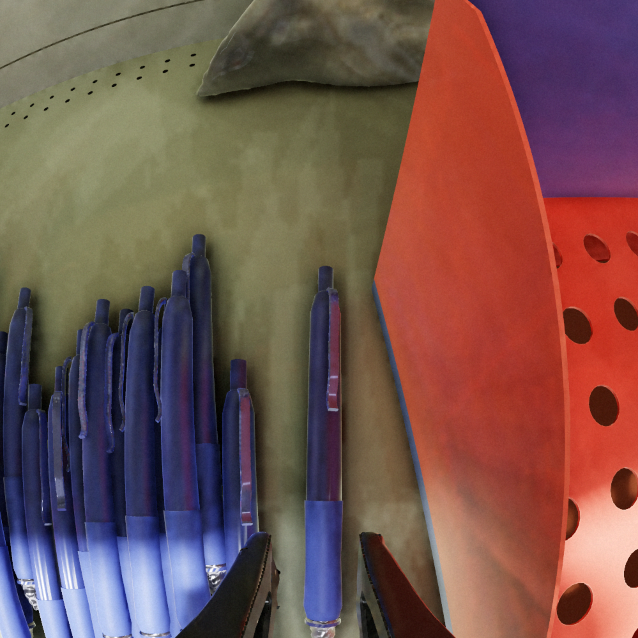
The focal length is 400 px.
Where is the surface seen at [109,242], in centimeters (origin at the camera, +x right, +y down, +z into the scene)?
(-10.0, -3.7, 17.2)

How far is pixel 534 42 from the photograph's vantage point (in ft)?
0.206

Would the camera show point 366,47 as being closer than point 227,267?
No

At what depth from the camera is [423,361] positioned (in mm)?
107

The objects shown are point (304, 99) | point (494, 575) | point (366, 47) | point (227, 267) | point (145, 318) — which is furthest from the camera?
point (304, 99)

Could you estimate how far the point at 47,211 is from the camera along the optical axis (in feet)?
0.600

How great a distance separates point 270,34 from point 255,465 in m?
0.205

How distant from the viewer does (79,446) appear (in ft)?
0.404

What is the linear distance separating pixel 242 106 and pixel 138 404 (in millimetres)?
177

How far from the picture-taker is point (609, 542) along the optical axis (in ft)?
0.236

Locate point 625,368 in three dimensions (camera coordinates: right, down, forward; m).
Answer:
(0.088, 0.014, 0.091)

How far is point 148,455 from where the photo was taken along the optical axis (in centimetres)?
12.1

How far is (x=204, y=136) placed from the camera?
20.1 cm

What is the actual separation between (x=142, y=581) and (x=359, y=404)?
98mm

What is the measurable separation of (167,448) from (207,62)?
256 mm

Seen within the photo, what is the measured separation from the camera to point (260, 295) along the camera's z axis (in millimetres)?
160
